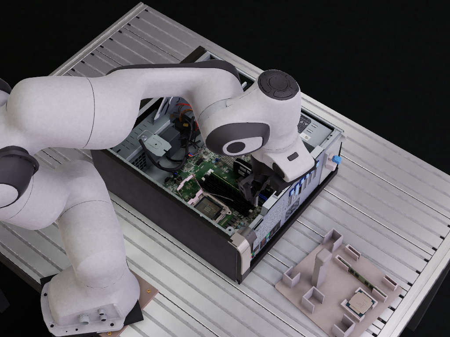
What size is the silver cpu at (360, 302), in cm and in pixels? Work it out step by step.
True span: about 5.2 cm
Opposite edges: (352, 311), (367, 295)
Span in pixels = sqrt((367 - 352)^2 + (311 - 295)^2) = 22 px
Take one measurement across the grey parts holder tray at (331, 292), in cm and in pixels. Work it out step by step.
True span: about 21.7 cm
Opposite edges: (304, 258), (375, 320)
Span in pixels = sqrt((375 - 304)^2 + (320 - 258)^2) = 94 px
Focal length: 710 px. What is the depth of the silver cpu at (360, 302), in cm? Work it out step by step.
Distance from the camera = focal length * true span / span in pixels = 710 * 5.2 / 22 = 167.8 cm
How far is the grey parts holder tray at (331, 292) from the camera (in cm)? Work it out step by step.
Distance from the camera = focal length * true span / span in pixels = 710 * 21.7 / 94 = 163.9 cm
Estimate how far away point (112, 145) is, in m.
1.10
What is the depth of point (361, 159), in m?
1.89
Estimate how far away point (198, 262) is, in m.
1.71
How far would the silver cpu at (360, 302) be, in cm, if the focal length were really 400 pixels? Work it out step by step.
Distance from the camera = focal length * true span / span in pixels = 400 * 5.2 / 22 = 94.5 cm
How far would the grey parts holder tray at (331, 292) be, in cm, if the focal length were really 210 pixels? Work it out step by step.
Distance from the camera = focal length * true span / span in pixels = 210 * 21.7 / 94 = 48.5 cm
